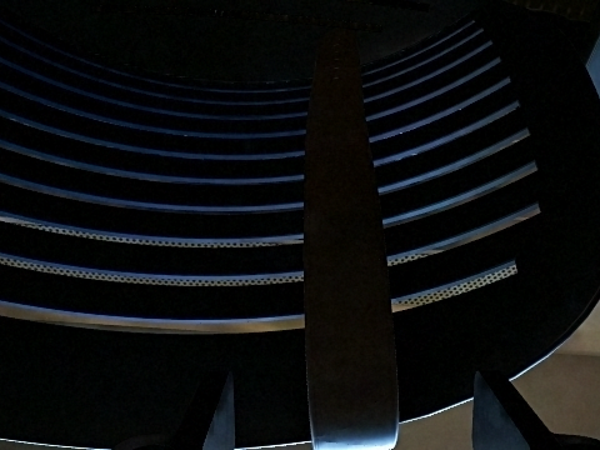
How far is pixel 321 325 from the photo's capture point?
0.234 meters

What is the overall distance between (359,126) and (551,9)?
769mm

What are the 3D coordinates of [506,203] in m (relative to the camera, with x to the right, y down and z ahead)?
(0.102, -0.011, 0.272)

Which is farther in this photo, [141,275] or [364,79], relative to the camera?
[364,79]

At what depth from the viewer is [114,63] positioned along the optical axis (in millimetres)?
453

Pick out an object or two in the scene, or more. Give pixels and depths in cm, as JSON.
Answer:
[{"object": "belt", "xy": [343, 153], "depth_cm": 30.6}]

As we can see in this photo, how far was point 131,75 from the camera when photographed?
443 millimetres

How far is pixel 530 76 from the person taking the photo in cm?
31.8

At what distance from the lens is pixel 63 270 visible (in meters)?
0.541

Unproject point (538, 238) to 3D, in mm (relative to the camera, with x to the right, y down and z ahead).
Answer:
(109, 6, 251)

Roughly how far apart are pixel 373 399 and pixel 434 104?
20.3cm

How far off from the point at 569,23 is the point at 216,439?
389 mm

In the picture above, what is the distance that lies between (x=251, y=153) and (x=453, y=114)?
0.429 ft

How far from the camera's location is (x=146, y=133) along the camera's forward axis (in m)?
0.378

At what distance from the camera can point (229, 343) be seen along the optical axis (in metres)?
0.271

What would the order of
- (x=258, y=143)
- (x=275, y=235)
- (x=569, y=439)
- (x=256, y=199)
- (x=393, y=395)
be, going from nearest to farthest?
(x=569, y=439) < (x=393, y=395) < (x=275, y=235) < (x=256, y=199) < (x=258, y=143)

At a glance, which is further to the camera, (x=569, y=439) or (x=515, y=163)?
(x=515, y=163)

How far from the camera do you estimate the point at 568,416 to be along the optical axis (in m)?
0.514
